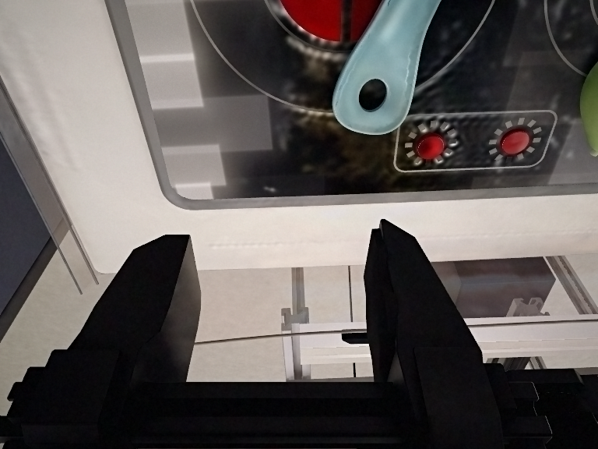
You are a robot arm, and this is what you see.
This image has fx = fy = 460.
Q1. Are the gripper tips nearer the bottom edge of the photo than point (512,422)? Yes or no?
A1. No.

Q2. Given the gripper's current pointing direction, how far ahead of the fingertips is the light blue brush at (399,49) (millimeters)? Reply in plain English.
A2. The remaining forward travel before the fingers are even with the light blue brush at (399,49) is 85 millimetres.

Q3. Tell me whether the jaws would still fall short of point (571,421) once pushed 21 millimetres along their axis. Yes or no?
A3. yes

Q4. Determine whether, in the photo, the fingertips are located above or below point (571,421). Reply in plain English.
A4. In the photo, the fingertips are above point (571,421).

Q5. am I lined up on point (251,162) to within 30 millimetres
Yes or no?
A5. no

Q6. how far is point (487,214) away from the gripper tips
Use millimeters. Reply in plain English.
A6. The straight-line distance between the gripper tips and point (487,214) is 154 millimetres.

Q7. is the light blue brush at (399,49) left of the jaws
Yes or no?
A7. no

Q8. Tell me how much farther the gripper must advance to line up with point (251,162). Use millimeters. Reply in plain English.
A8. The approach-axis offset between the TCP and point (251,162) is 86 millimetres.

